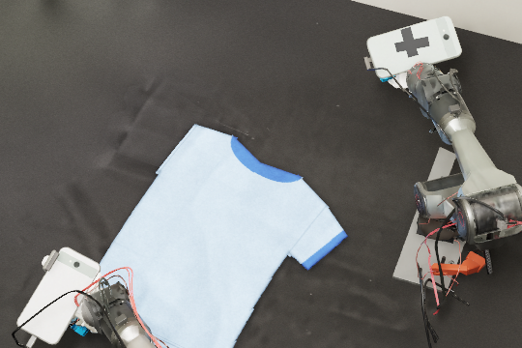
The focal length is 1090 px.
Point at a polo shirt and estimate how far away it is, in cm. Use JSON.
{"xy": [211, 228], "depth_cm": 201.3}
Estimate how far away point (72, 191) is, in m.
2.06
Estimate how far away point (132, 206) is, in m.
2.04
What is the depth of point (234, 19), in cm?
219.6
